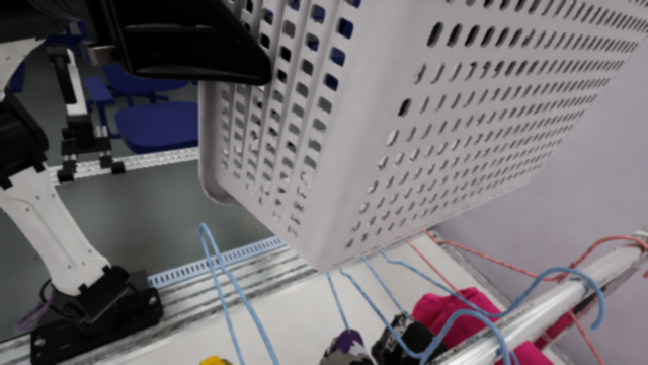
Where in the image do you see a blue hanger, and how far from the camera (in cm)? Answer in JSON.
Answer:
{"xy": [598, 290], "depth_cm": 26.4}

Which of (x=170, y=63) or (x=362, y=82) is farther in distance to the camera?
(x=170, y=63)

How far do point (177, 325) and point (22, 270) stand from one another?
1.120 feet

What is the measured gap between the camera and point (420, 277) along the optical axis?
33.59 inches

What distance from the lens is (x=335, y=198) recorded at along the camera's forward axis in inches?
6.13

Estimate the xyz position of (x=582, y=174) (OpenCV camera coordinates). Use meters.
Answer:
(0.557, -0.016, 0.707)

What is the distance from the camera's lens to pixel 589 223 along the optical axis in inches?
28.11

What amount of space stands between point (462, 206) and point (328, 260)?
0.447 feet

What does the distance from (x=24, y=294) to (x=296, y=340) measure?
1.757 feet

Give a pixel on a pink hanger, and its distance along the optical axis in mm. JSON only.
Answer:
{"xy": [611, 237], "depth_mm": 339}

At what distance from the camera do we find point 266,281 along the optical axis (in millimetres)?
773

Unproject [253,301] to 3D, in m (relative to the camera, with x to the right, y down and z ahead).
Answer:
(-0.158, 0.266, 0.736)

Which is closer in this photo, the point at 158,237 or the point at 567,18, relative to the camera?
the point at 567,18

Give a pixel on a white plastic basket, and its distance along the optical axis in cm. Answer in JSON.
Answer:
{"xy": [372, 96], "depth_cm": 12.3}

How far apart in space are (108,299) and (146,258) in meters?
0.236

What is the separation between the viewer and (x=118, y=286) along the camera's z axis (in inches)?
21.17

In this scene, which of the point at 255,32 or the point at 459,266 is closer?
the point at 255,32

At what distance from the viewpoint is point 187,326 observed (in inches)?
26.19

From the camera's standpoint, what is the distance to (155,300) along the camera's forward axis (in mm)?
643

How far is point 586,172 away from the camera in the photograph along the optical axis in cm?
70.0
